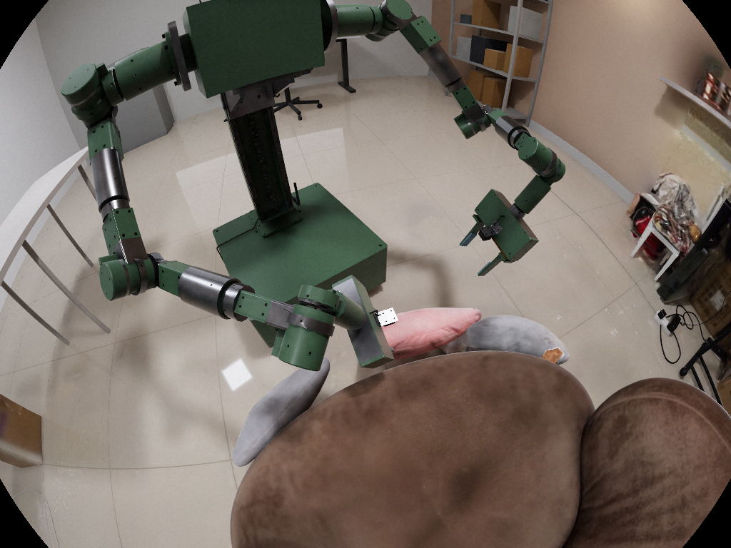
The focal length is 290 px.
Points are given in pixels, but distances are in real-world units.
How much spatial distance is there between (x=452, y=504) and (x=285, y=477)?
0.935 ft

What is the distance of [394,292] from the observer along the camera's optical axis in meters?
1.146

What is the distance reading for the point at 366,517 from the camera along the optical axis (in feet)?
1.138

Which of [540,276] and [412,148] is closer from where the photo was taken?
[540,276]

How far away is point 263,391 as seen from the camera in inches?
35.14

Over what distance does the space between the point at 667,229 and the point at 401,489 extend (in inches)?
69.63

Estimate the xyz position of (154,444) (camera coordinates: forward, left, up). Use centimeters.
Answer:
(72.5, 77.2, -62.6)

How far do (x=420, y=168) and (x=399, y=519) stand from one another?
179.3 centimetres

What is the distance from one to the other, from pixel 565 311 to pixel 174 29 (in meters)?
1.547

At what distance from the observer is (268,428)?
1.579 ft

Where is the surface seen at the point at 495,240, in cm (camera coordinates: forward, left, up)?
(59.5, -29.0, 7.4)

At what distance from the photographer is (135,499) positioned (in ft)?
1.869

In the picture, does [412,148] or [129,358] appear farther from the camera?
[412,148]

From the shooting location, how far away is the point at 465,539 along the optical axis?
1.023 ft

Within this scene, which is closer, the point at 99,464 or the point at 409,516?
the point at 409,516

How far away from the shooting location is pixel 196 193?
170.8 cm

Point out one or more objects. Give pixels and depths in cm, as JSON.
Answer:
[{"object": "plastic bag", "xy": [682, 215], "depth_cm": 87.2}, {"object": "dark upright slab", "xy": [673, 290], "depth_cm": 92.4}, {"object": "stool", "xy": [669, 244], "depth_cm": 96.0}, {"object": "grey pillow", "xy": [282, 409], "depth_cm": 50.7}]

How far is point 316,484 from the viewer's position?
15.16 inches
